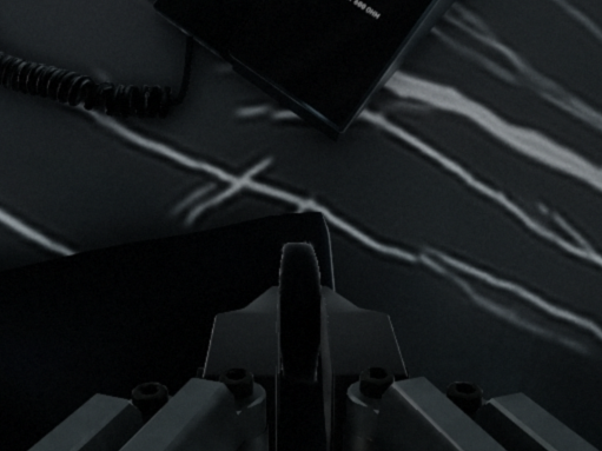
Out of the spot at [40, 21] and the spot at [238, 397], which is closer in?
spot at [238, 397]
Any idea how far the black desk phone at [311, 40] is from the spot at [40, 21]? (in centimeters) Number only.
14.7
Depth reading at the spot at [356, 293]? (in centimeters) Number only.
35.2
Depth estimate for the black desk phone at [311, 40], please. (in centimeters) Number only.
36.1
